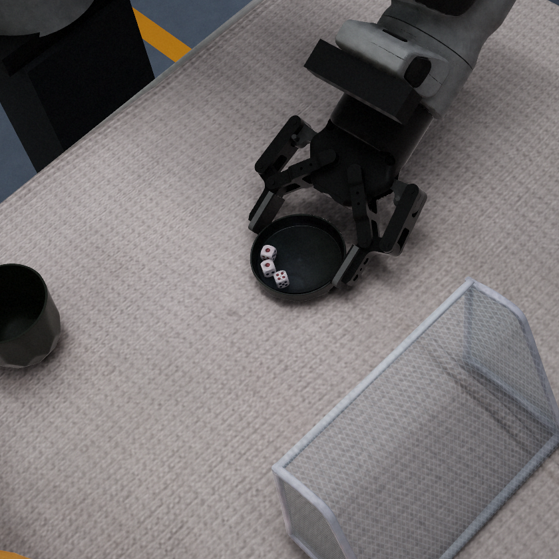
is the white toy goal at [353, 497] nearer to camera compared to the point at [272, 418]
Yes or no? Yes.
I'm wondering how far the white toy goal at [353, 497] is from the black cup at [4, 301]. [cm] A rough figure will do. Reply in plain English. Close to 38 cm.
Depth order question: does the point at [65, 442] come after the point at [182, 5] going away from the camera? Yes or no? No.
